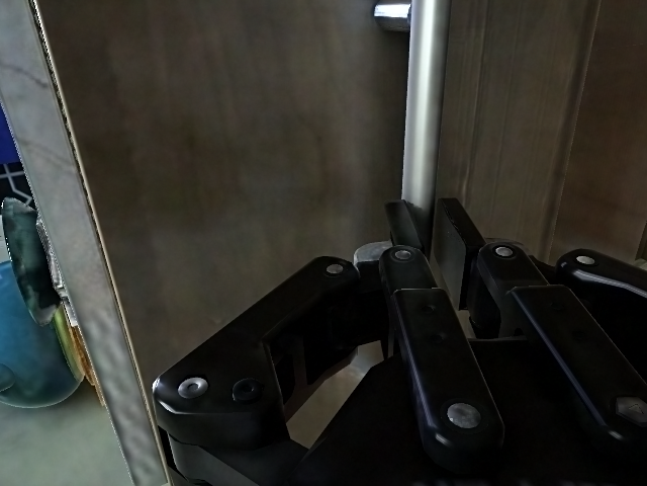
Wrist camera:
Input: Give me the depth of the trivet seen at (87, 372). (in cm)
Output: 62.7 cm
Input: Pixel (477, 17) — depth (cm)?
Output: 17.3 cm
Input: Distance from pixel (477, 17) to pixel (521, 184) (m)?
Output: 0.077 m
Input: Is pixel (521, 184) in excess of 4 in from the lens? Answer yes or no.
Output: yes
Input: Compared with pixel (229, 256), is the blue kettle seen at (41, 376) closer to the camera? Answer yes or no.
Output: no
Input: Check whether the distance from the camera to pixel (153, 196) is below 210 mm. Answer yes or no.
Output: yes
